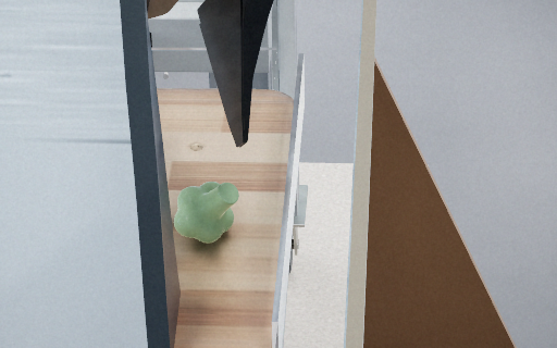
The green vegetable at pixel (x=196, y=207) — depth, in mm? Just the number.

1053

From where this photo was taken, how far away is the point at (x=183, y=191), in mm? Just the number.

1058

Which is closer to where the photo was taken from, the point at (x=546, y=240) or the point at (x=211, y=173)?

point at (x=211, y=173)

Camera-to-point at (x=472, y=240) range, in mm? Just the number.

1957

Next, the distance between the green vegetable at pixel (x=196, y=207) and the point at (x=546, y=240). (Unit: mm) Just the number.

952

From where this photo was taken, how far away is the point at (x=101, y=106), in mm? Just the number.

911

